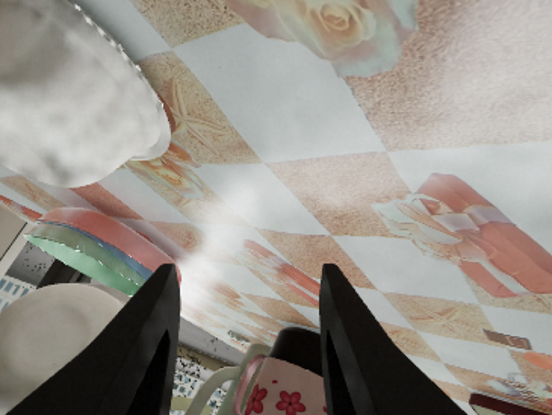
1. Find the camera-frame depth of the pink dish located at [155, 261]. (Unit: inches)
17.0 in
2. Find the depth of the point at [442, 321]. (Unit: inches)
12.2 in
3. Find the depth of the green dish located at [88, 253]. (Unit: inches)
15.3 in
